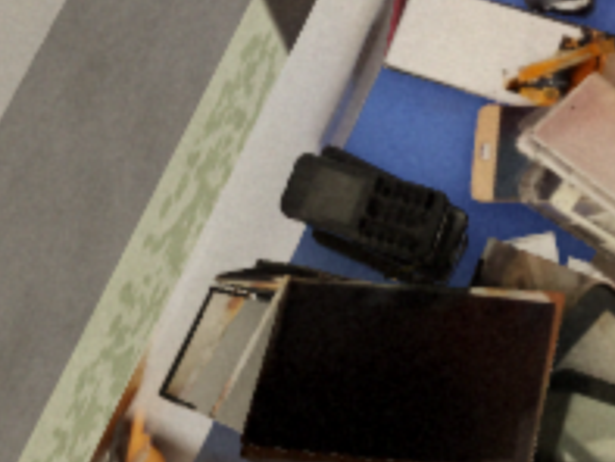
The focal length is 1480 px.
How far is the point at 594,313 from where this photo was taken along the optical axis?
0.964 metres

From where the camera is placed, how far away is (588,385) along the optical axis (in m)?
0.949

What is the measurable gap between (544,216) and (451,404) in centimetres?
16.9

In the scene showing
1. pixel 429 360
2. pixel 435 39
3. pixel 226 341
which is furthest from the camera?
pixel 435 39

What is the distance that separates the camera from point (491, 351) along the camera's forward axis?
902 millimetres

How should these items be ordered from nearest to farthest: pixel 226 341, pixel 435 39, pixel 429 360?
pixel 429 360 < pixel 226 341 < pixel 435 39

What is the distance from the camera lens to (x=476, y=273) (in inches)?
38.97

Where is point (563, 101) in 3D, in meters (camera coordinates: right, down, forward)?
(0.177, -0.090, 1.014)

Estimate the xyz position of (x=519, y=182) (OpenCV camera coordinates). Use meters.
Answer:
(0.145, -0.033, 1.009)

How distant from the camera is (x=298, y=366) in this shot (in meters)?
0.920

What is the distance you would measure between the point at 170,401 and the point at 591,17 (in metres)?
0.401

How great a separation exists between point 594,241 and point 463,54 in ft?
0.571

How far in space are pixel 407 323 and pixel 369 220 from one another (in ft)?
0.339

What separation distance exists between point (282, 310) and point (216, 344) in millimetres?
59

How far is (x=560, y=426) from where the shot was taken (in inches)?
37.20

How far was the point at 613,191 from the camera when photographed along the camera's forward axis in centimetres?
97.9

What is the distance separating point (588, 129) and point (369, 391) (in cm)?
24.6

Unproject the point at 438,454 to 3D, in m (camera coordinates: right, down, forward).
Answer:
(0.079, 0.133, 0.890)

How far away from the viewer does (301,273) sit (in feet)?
3.128

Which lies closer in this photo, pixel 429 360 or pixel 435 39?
pixel 429 360

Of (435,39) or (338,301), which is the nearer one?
(338,301)

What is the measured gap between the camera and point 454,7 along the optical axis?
1.069 m
